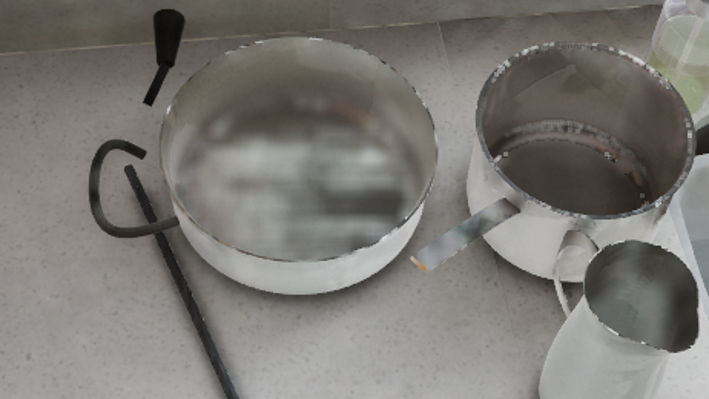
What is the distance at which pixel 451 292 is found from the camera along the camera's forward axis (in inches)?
39.39

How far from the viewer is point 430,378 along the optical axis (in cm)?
95.8

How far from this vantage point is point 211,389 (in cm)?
94.6

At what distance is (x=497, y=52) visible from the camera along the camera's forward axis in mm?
1143

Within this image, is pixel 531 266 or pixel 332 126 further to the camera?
pixel 332 126

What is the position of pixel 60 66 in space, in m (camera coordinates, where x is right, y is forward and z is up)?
(-0.255, 1.111, 0.115)

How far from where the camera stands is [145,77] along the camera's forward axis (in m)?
1.108

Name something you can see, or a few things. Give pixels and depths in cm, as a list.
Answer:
- pan (252, 166): 105.6 cm
- metal pot (545, 137): 108.5 cm
- pitcher (602, 370): 84.6 cm

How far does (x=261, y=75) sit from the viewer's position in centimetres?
107.5

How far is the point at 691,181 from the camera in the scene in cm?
112.7

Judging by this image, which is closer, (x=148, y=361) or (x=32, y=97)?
(x=148, y=361)

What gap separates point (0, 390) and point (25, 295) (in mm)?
80

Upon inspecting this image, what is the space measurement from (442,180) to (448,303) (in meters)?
0.118

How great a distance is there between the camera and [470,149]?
1.080 meters

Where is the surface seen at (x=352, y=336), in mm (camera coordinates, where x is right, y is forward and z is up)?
(-2, 975, -106)

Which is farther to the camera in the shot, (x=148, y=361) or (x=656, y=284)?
(x=148, y=361)

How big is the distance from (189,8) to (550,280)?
1.278ft

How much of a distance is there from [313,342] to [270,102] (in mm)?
233
